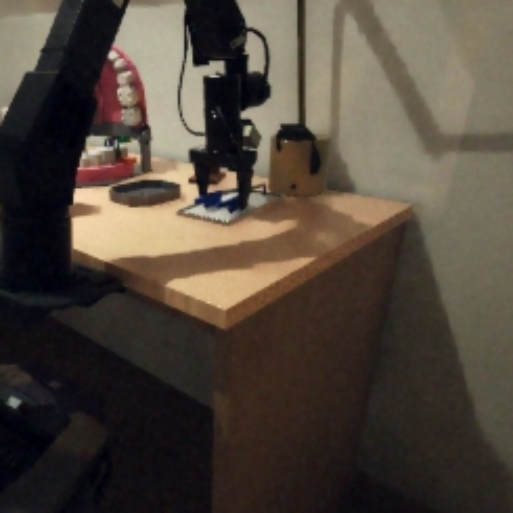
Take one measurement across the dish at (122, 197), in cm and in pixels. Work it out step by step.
Physical size ≈ 12.8 cm
Opposite edges: (109, 193), (180, 193)
Apparent size = 180 - 109 = 71 px
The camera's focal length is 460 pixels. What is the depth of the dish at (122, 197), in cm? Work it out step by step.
Depth = focal length * physical size / apparent size = 460 * 12.8 / 71 = 82.9 cm
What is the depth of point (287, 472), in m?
0.791
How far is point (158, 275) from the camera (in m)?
0.559
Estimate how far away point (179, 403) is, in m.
1.496
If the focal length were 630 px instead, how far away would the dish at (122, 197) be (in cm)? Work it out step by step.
Depth = focal length * physical size / apparent size = 630 * 12.8 / 71 = 113.6 cm
